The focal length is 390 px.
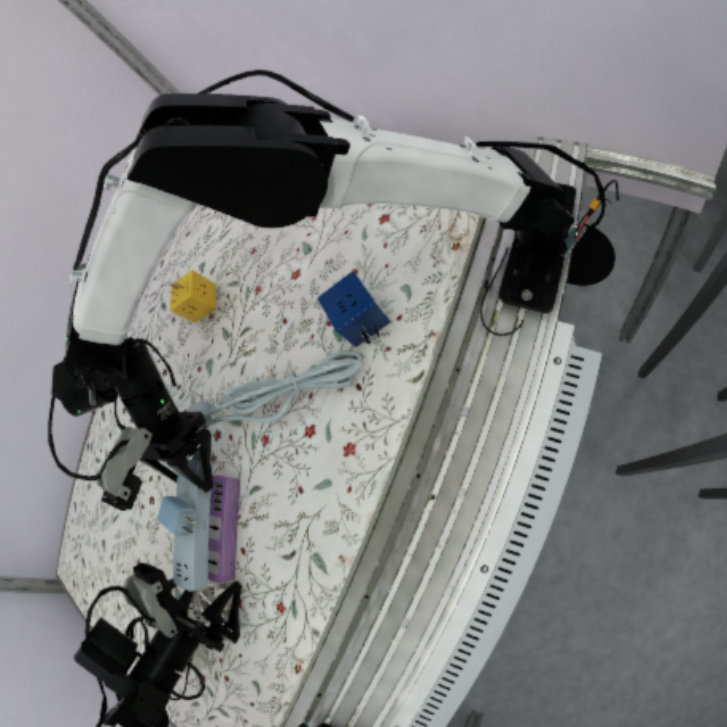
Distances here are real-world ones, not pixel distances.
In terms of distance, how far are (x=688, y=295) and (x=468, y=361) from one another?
1.10m

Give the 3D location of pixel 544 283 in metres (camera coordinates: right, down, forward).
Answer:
(0.217, -0.096, 0.427)

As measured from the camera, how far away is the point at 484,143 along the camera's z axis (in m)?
0.30

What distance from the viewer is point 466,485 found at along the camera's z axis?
0.41 meters

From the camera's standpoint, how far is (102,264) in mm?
243

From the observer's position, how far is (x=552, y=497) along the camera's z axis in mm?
369

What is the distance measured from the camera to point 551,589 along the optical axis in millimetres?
905

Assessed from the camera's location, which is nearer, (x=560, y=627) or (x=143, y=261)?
(x=143, y=261)

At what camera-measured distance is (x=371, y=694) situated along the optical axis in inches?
14.33

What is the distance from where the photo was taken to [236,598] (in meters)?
0.44

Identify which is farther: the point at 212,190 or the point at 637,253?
the point at 637,253

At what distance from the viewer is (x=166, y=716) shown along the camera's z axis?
0.27 m

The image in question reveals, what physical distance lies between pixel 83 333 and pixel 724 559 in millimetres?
1502

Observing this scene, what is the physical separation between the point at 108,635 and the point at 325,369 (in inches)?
17.35

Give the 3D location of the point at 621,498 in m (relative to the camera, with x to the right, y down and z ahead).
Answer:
(0.740, 0.390, 0.906)

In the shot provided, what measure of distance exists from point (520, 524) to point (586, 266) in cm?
32.4

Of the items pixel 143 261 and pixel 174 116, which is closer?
pixel 174 116
